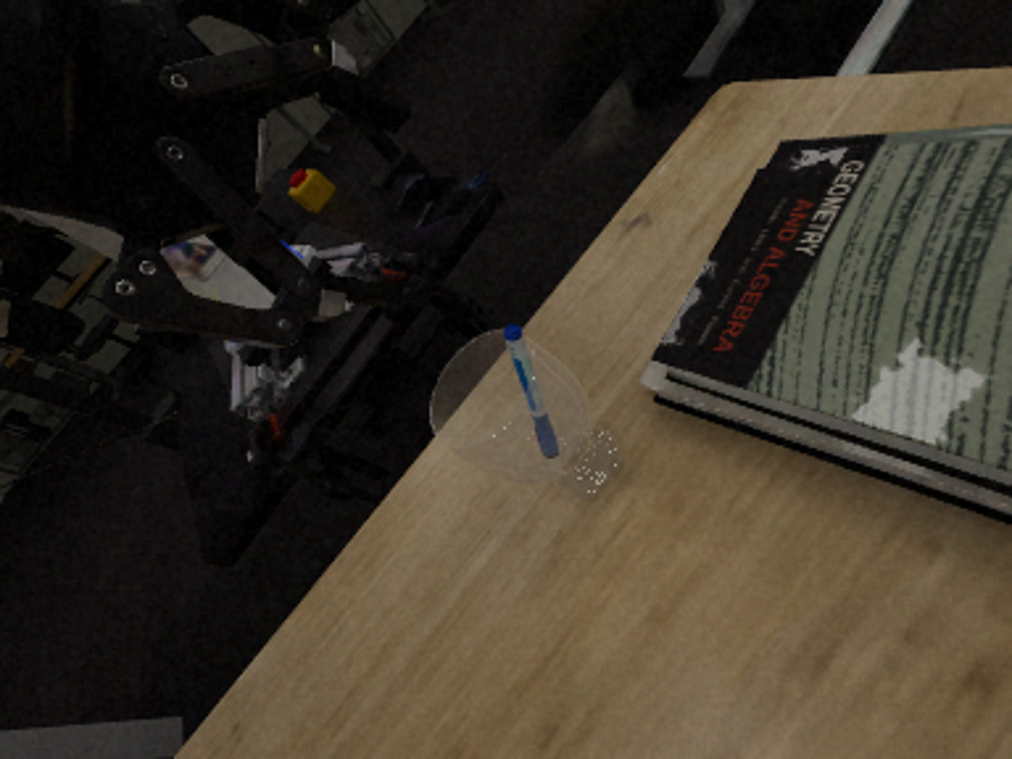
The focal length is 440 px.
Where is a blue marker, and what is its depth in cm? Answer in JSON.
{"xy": [525, 370], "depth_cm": 25.2}
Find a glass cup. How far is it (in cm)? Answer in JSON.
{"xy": [544, 420], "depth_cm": 24.1}
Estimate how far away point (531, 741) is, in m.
0.278
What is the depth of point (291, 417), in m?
0.553
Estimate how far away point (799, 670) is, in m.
0.226
